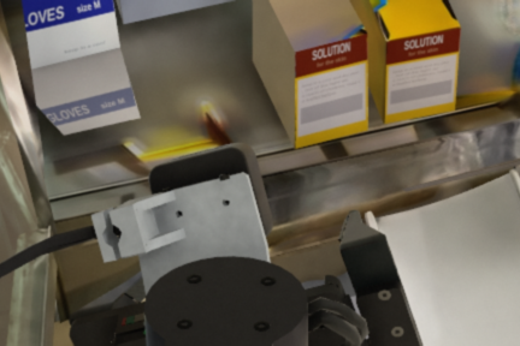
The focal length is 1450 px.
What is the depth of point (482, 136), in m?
1.06
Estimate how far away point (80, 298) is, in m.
1.06
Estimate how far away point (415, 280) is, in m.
0.99
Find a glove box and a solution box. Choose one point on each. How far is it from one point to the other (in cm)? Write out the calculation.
Glove box: pixel (106, 96), depth ≈ 107.0 cm
Solution box: pixel (320, 87), depth ≈ 101.4 cm
Difference in the image plane ≈ 15.7 cm
Depth difference = 107.0 - 101.4 = 5.6 cm
Straight-line distance = √(difference in the image plane² + depth difference²) = √(15.7² + 5.6²) = 16.7 cm
